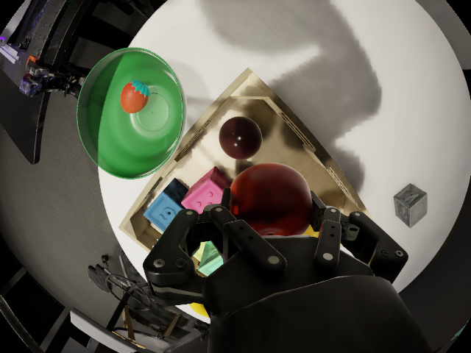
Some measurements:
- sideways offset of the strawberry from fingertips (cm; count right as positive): -16.0
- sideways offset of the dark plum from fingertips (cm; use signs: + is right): -2.2
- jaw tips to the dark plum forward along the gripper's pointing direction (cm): 5.0
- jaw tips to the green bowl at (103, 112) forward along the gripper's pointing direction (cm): 6.8
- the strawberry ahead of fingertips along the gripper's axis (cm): 6.8
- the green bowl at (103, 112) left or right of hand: left
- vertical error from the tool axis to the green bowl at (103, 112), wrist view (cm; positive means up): 8.8
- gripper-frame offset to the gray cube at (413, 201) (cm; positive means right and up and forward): (29.5, -4.8, 5.3)
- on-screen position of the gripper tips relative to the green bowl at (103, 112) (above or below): below
